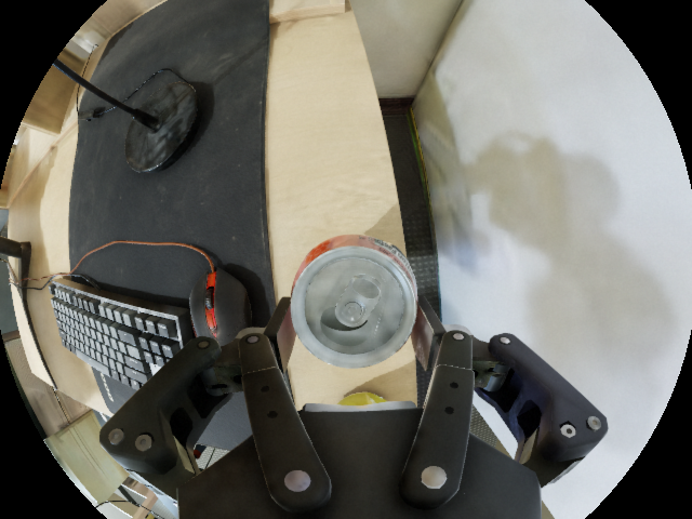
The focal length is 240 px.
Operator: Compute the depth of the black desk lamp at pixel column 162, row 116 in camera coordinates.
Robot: approximately 193 mm
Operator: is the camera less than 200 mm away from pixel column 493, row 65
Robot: nope
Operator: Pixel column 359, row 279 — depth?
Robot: approximately 103 mm
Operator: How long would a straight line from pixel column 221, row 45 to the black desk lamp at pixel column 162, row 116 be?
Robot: approximately 126 mm
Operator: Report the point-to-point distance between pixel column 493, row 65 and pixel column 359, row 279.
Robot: approximately 600 mm
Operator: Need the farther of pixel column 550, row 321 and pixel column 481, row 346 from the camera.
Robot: pixel column 550, row 321
